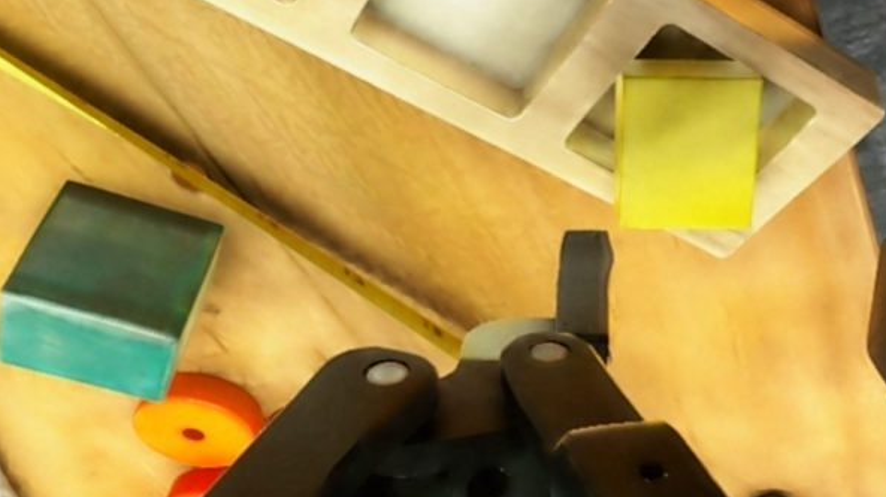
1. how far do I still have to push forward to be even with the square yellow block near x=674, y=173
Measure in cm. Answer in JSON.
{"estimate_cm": 4.6}
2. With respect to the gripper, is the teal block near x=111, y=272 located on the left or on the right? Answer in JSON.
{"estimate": "left"}
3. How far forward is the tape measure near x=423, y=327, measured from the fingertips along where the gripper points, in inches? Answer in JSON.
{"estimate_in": 3.2}
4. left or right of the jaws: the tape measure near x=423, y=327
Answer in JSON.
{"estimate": "left"}
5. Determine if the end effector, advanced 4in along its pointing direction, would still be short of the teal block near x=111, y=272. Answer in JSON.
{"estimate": false}
